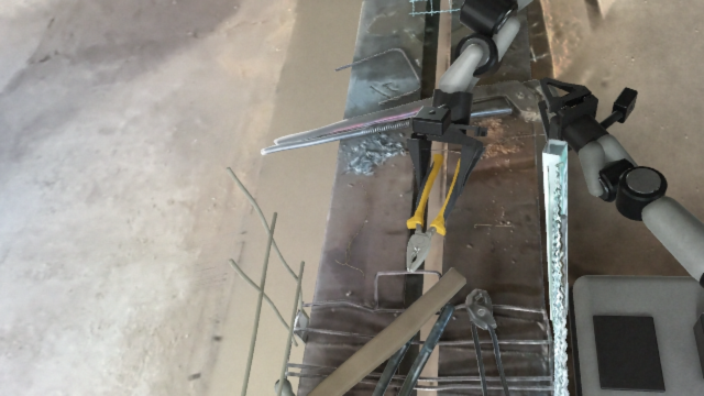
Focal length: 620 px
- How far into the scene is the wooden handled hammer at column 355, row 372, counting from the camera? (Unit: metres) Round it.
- 0.92 m
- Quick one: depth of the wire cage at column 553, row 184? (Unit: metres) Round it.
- 0.73 m
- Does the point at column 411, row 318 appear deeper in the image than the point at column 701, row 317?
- no
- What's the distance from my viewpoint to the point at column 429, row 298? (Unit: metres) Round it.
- 0.95 m
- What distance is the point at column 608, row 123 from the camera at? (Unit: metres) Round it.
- 1.00 m
